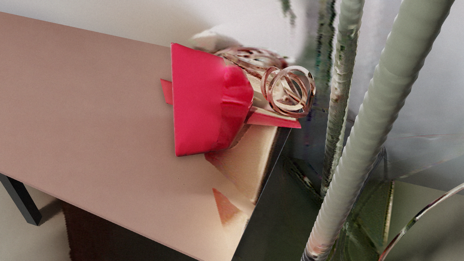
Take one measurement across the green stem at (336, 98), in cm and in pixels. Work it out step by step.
Real span ~ 2.4 cm
Endpoints: (330, 97), (349, 100)
Apparent span = sqrt((349 - 330)**2 + (100 - 97)**2) = 19 px
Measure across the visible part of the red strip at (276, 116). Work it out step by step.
Real span ~ 6.5 cm
Endpoints: (247, 114), (298, 119)
Apparent span = sqrt((298 - 247)**2 + (119 - 114)**2) = 51 px
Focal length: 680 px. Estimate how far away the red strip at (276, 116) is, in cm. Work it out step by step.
Distance = focal length * real span / apparent span = 680 * 6.5 / 51 = 86.7 cm
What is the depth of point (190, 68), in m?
0.857
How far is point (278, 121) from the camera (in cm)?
87.4
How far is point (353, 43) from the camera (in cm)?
74.3
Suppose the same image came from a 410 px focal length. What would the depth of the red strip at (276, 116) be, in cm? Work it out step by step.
Distance = focal length * real span / apparent span = 410 * 6.5 / 51 = 52.3 cm
